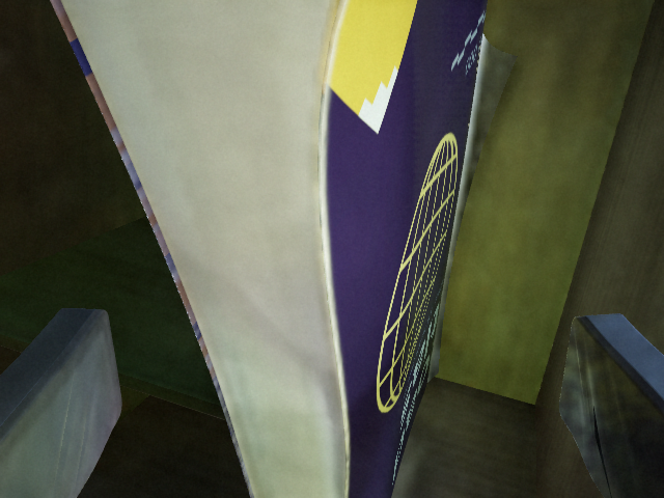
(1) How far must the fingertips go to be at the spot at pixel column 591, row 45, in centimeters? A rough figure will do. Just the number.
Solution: 28
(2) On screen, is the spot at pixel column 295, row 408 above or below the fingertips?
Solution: below
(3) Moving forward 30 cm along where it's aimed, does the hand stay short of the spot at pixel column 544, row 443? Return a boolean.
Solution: false
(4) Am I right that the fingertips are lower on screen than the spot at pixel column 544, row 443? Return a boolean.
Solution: false
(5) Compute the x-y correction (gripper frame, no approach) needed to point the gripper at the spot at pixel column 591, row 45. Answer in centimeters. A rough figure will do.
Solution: right by 14, then up by 5
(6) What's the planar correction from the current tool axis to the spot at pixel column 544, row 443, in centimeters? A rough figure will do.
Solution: right by 12, then down by 17
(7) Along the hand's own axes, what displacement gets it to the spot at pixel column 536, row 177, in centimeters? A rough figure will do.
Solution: right by 12, then down by 3, then forward by 24
